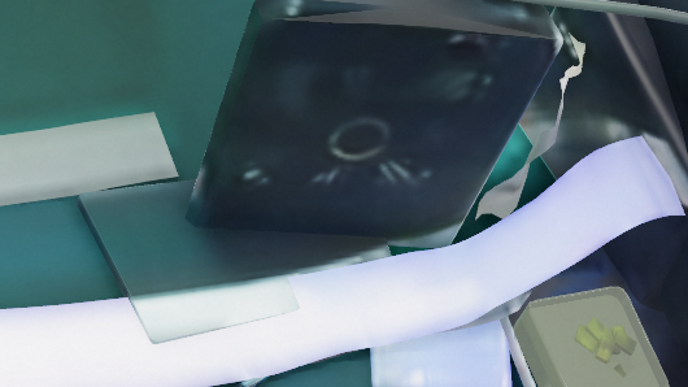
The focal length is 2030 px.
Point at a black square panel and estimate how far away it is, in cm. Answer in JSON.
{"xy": [399, 111], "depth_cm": 95.5}
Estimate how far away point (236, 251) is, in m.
1.032
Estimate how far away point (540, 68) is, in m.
0.926
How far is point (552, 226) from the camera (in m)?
0.999
